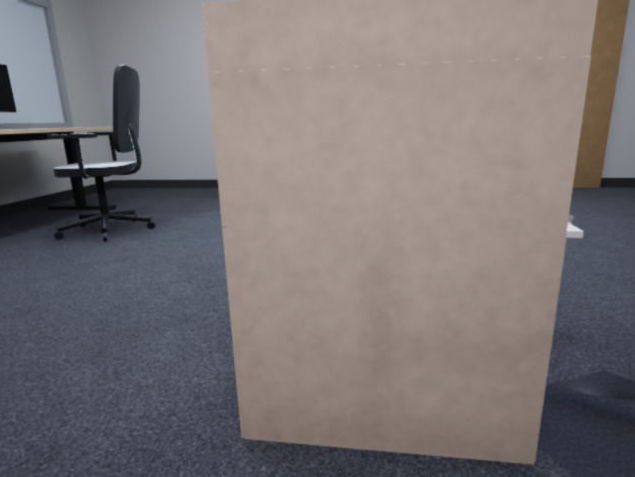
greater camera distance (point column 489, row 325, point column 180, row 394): point column 180, row 394
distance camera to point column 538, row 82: 0.711 m
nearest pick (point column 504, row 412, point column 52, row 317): point column 504, row 412
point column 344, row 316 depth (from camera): 0.886 m
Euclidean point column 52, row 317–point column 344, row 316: 1.401 m
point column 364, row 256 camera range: 0.843 m
